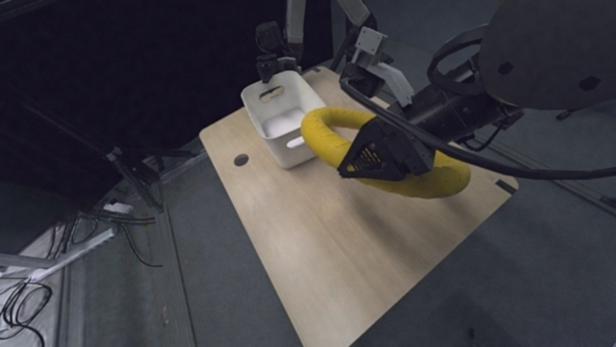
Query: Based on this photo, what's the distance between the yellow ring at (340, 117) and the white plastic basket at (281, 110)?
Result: 14.5 inches
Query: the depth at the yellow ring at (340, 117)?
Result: 16.1 inches
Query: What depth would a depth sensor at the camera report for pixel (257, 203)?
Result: 21.7 inches
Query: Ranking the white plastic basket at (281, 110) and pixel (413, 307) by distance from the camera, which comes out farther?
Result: pixel (413, 307)
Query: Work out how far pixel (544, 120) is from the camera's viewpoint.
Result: 48.9 inches
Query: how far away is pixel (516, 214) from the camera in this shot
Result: 38.5 inches
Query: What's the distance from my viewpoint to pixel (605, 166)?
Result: 40.6 inches
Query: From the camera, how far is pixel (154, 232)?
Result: 49.7 inches
